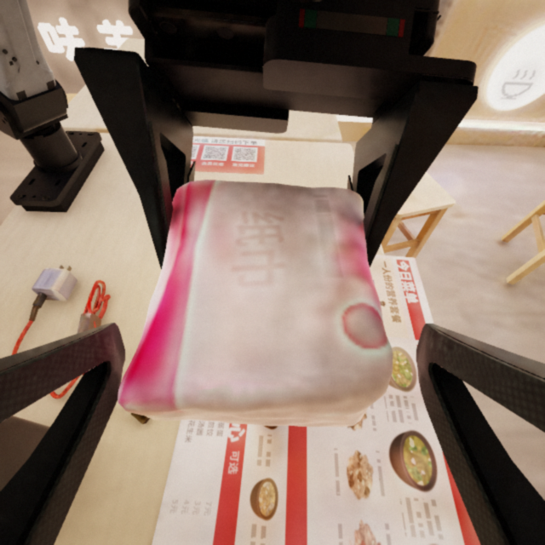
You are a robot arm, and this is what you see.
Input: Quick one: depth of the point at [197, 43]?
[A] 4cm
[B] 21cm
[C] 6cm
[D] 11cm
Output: D
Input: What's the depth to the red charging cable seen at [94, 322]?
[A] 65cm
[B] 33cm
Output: B
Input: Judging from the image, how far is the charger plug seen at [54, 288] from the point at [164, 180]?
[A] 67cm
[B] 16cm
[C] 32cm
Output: C
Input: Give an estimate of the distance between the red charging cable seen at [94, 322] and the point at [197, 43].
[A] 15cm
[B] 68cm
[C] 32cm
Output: C
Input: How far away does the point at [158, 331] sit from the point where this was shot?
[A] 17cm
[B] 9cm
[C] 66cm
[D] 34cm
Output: B
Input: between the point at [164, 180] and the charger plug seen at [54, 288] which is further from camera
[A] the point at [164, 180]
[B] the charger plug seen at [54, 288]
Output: B
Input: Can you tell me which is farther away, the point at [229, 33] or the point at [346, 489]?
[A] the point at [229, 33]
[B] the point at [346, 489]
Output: B
